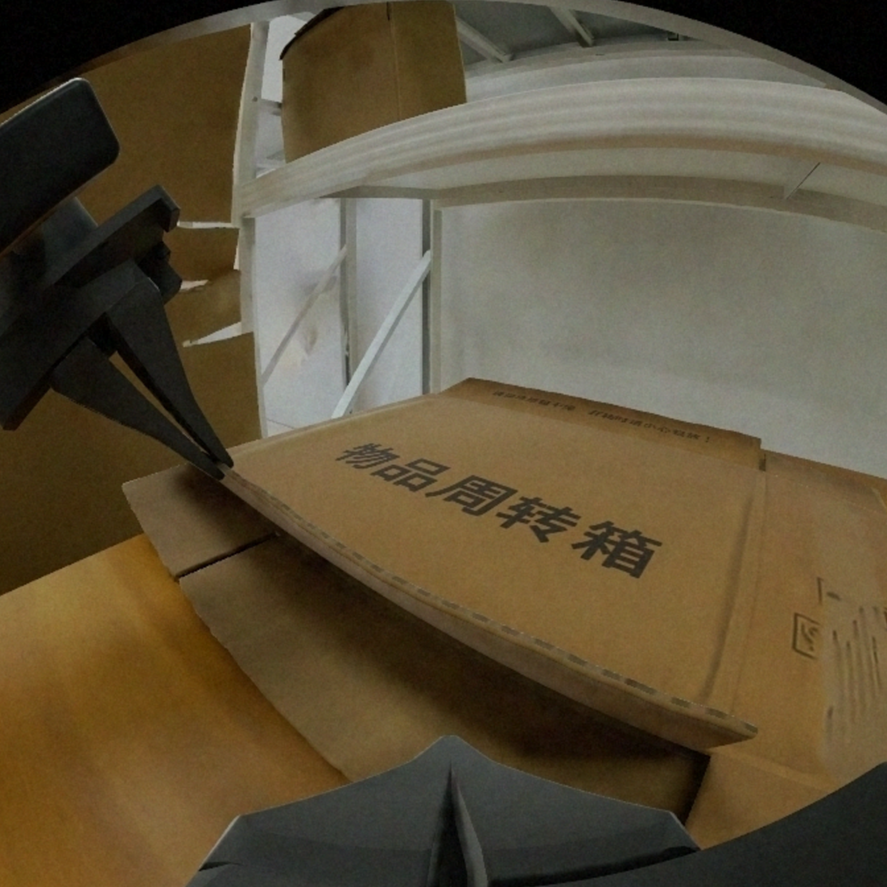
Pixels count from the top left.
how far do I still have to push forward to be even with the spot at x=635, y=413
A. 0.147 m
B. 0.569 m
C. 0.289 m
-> C
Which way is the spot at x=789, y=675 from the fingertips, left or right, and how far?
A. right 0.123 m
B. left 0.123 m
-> A
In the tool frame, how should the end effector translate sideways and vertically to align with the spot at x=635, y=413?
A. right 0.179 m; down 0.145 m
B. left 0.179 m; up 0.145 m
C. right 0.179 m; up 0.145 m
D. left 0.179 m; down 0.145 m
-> C
